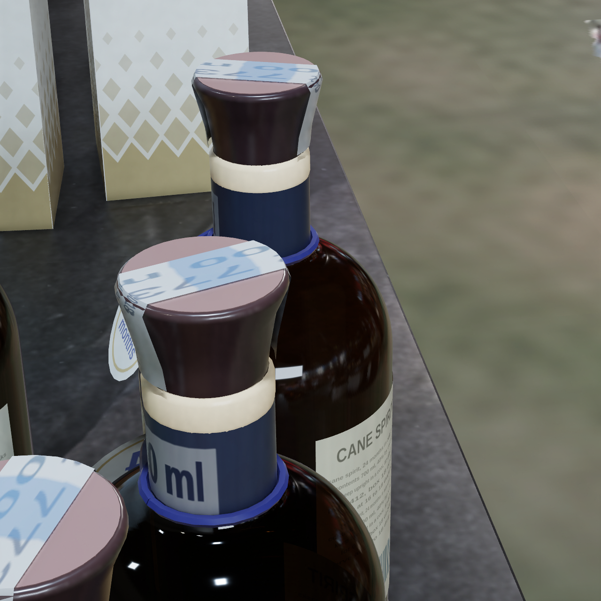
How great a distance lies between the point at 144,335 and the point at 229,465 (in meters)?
0.042

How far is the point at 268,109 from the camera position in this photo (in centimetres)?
47.1

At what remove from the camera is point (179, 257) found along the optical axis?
1.209 feet

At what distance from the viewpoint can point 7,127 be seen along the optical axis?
0.899 metres

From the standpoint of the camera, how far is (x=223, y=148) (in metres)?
0.486

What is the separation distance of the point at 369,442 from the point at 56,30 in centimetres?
84.4

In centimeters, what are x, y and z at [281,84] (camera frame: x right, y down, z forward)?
(-0.6, -7.0, 47.5)

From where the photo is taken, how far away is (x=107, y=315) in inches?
32.87

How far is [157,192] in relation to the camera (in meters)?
0.974

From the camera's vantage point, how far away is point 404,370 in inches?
30.61

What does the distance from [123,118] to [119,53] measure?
43mm

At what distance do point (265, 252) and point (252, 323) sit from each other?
0.085 ft

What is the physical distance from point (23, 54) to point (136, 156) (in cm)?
11.3

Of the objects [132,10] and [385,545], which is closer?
[385,545]

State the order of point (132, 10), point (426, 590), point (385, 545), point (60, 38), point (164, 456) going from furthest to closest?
point (60, 38)
point (132, 10)
point (426, 590)
point (385, 545)
point (164, 456)

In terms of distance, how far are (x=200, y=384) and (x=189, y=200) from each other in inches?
24.35

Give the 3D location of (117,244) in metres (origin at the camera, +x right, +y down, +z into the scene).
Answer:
(-0.114, -0.035, 0.913)

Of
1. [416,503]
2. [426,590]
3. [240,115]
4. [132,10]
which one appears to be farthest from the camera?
[132,10]

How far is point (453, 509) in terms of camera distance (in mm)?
671

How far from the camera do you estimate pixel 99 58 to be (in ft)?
3.027

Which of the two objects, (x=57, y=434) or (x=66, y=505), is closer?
(x=66, y=505)

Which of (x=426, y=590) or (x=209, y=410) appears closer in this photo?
(x=209, y=410)

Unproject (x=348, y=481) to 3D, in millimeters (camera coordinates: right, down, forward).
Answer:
(17, 64, 521)
